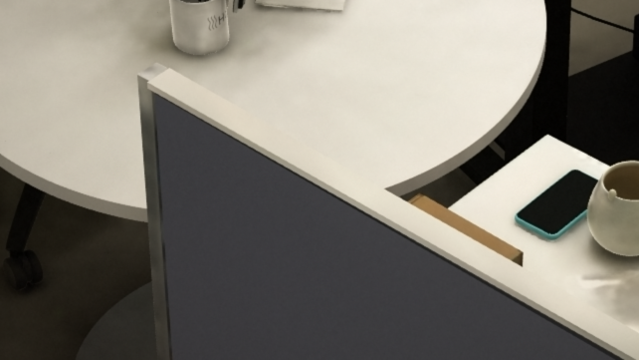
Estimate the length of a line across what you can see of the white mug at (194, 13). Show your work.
True size ≈ 8.1 cm
Edge pixels: (171, 15), (226, 11)
Size in pixels = √((226 − 171)² + (15 − 11)²) = 55 px
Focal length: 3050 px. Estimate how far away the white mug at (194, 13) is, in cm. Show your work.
Depth = focal length × true size / size in pixels = 3050 × 8.1 / 55 = 449.2 cm
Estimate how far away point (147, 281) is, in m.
5.17
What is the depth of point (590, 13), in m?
5.77
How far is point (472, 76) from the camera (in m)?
4.40
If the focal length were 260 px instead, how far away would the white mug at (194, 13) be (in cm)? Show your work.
Depth = focal length × true size / size in pixels = 260 × 8.1 / 55 = 38.3 cm
